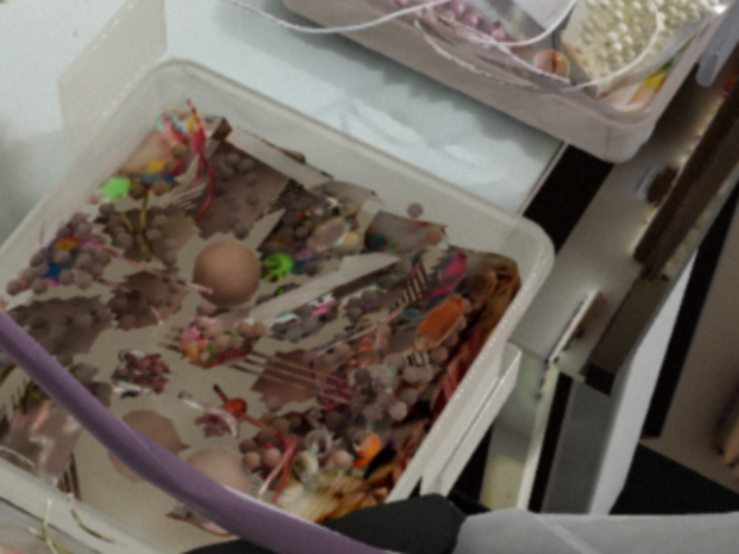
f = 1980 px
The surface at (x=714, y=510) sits 168.7cm from the camera.
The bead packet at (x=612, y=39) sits 71.5cm from the camera.
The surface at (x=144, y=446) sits 34.0cm from the camera.
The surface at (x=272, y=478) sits 62.7cm from the camera.
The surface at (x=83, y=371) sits 64.3cm from the camera.
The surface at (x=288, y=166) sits 69.7cm from the camera.
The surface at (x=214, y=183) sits 69.9cm from the camera.
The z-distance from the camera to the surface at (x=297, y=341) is 66.6cm.
